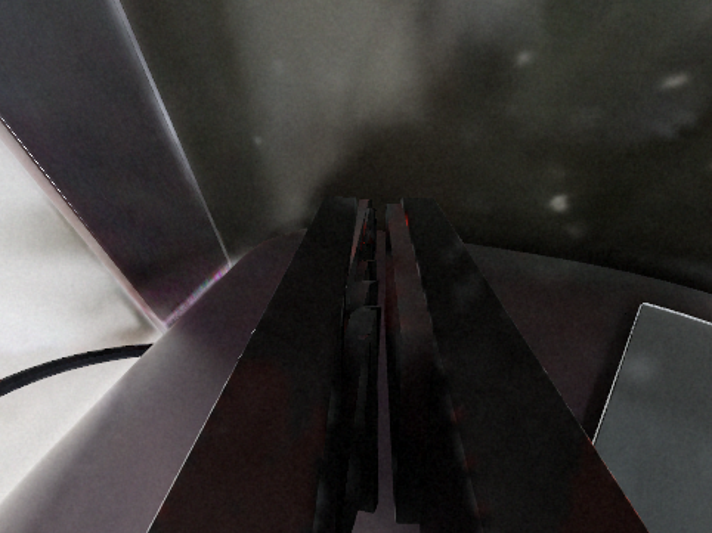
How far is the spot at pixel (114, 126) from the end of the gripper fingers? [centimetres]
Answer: 18.5
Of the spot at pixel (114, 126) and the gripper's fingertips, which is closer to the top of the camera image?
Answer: The spot at pixel (114, 126)
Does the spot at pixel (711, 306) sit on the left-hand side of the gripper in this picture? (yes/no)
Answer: No
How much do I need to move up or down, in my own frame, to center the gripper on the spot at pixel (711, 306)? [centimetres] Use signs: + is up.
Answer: -2.3
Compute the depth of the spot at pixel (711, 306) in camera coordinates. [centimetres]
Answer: 11.4
